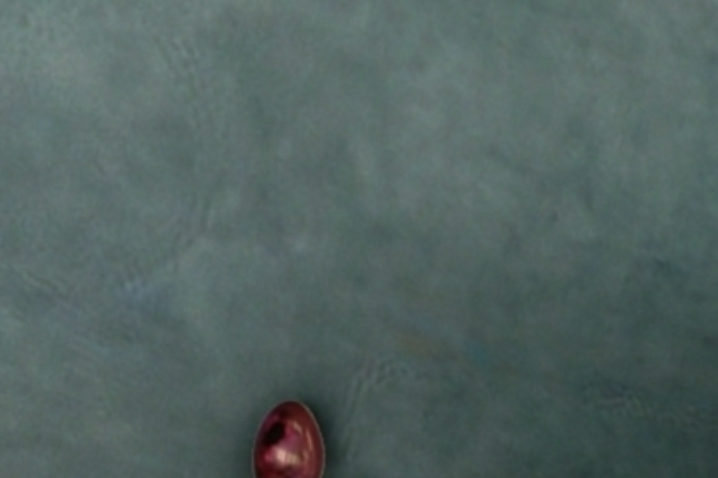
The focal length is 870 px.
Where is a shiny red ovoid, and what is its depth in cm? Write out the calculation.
Position in the image: (286, 439)
Edge pixels: (251, 450), (324, 450)
Size in pixels = 324 - 251 = 73 px
Real size ≈ 1.7 cm
Distance from the camera = focal length · real size / size in pixels = 870 · 1.7 / 73 = 20.3 cm
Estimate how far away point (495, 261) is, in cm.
20.1
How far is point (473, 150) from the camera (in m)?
0.198
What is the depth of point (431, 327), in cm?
20.4
